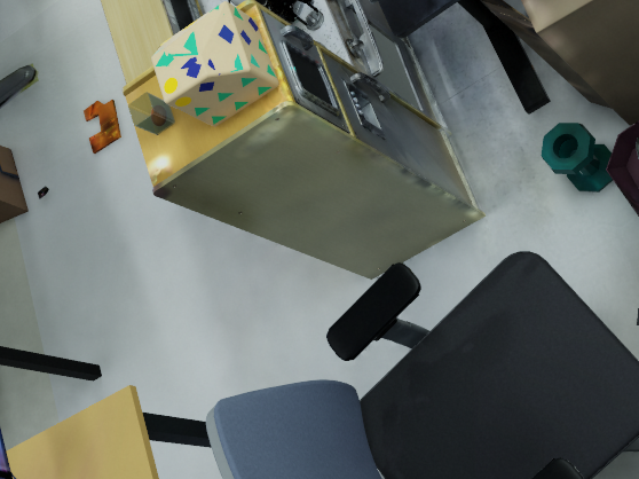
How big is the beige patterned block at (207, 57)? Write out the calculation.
True size ≈ 20.8 cm
Endpoints: (186, 26), (242, 109)
Size in pixels = √((242 - 186)² + (109 - 26)²) = 100 px
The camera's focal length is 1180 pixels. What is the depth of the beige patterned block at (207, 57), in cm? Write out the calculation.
Distance = focal length · true size / size in pixels = 1180 · 20.8 / 100 = 245.4 cm
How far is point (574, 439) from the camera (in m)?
2.500
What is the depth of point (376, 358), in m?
3.355
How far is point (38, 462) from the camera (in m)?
2.721
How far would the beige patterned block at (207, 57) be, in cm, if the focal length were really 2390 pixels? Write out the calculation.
Distance = focal length · true size / size in pixels = 2390 · 20.8 / 100 = 497.1 cm
